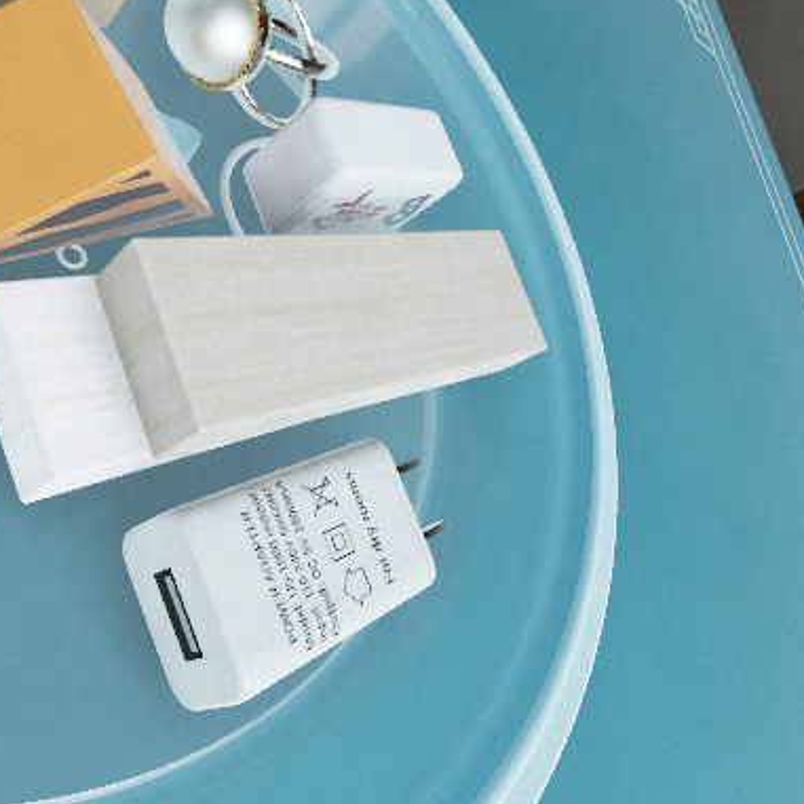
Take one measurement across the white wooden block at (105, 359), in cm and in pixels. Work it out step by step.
Physical span ≈ 3.1 cm
Edge pixels: (81, 274), (138, 470)
Apparent span = √((138 − 81)² + (470 − 274)²) = 204 px
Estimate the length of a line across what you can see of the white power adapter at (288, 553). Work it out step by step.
Physical span ≈ 2.8 cm
Edge pixels: (260, 477), (324, 651)
Apparent span = √((324 − 260)² + (651 − 477)²) = 185 px
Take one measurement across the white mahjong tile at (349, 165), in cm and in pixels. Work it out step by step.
Physical span ≈ 4.7 cm
Edge pixels: (244, 165), (459, 165)
Apparent span = 459 − 244 = 215 px
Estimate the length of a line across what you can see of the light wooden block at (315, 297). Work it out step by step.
Physical span ≈ 3.2 cm
Edge pixels: (299, 234), (345, 411)
Apparent span = √((345 − 299)² + (411 − 234)²) = 183 px
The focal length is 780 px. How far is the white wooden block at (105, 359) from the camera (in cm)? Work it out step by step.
Depth = focal length × physical span / apparent span = 780 × 3.1 / 204 = 11.9 cm
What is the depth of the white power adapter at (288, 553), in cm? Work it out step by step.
Depth = focal length × physical span / apparent span = 780 × 2.8 / 185 = 11.8 cm
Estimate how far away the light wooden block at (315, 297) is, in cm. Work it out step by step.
Depth = focal length × physical span / apparent span = 780 × 3.2 / 183 = 13.6 cm
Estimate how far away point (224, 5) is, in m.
0.152
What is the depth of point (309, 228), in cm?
16.8
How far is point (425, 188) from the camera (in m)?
0.172
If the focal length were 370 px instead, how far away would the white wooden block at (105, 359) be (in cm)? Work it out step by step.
Depth = focal length × physical span / apparent span = 370 × 3.1 / 204 = 5.6 cm
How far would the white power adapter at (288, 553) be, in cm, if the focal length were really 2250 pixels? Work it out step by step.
Depth = focal length × physical span / apparent span = 2250 × 2.8 / 185 = 34.1 cm
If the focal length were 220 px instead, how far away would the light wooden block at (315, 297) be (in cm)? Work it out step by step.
Depth = focal length × physical span / apparent span = 220 × 3.2 / 183 = 3.8 cm
